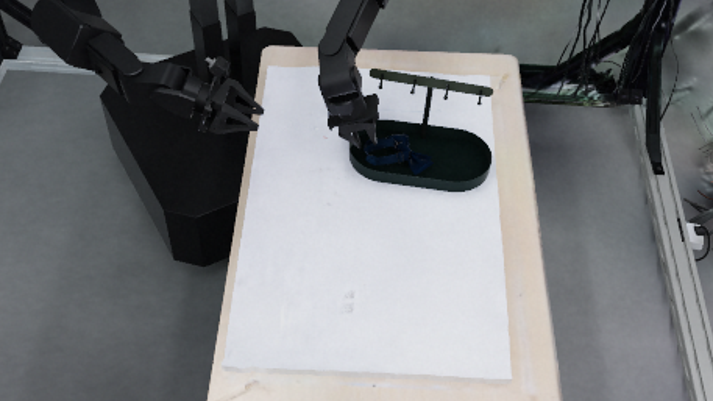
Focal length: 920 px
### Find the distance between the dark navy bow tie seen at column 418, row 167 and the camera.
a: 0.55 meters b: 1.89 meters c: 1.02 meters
b: 1.89 meters

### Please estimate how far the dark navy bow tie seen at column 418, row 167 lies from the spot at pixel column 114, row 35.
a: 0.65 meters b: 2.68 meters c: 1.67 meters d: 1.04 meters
a: 0.65 meters

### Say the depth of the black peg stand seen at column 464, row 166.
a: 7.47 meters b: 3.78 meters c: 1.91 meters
c: 1.91 meters

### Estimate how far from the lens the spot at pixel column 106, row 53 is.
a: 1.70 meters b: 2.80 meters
a: 1.70 meters

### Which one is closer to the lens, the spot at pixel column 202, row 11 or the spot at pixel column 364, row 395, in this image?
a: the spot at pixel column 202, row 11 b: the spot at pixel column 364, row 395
b: the spot at pixel column 364, row 395

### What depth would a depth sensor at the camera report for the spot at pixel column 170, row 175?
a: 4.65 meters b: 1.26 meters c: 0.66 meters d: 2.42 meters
d: 2.42 meters

